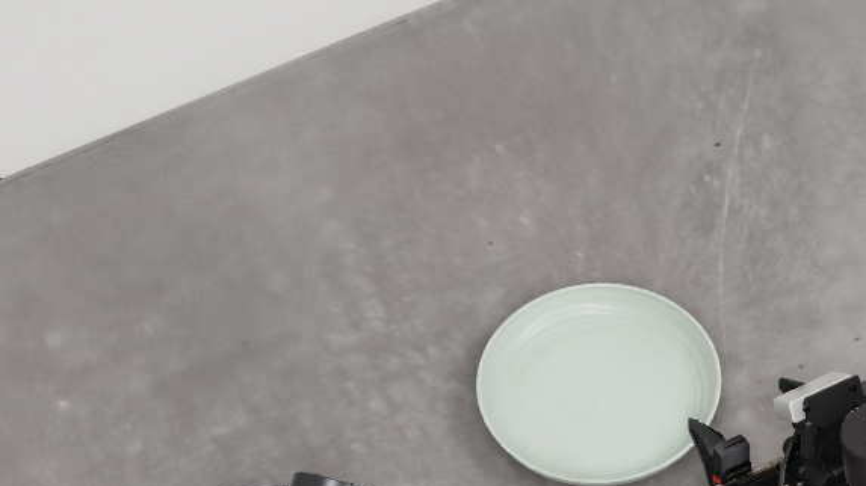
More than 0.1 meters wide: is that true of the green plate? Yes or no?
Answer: yes
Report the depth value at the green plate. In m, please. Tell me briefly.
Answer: Its depth is about 2.23 meters.
